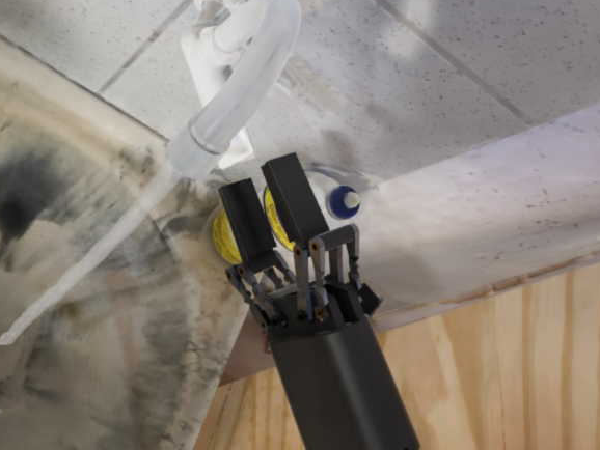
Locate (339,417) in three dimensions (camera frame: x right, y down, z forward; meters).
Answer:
(0.026, 0.125, 0.503)

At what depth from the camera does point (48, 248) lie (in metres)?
0.866

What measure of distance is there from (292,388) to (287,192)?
142 millimetres

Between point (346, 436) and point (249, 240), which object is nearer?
point (346, 436)

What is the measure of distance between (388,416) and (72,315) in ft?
1.643

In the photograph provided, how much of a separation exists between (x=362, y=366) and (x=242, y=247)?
0.128 metres

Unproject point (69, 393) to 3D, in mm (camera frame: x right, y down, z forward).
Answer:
(-256, 187, 864)

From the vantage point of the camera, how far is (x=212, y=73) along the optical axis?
20.65 inches

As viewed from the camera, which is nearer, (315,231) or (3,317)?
(315,231)

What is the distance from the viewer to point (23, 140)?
791mm

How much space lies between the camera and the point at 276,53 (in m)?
0.355

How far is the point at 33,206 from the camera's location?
844 millimetres

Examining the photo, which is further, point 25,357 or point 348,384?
point 25,357

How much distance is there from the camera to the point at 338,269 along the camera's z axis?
0.515 meters

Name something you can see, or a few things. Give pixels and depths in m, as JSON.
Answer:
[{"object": "white tap", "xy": [215, 120], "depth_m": 0.352}]

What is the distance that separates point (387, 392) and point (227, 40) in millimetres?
247

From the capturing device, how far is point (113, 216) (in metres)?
0.836

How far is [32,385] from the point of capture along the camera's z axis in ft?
2.833
